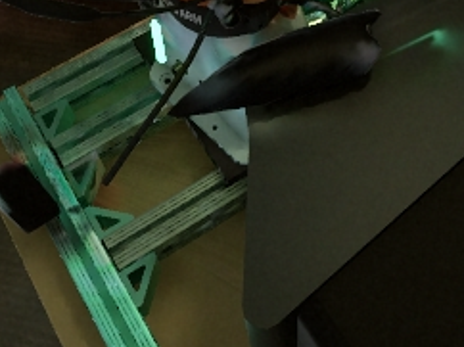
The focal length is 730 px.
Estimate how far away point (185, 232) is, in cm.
69.5
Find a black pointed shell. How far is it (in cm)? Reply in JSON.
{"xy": [284, 69], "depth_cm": 54.6}
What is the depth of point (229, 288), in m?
0.693
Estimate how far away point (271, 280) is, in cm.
49.3
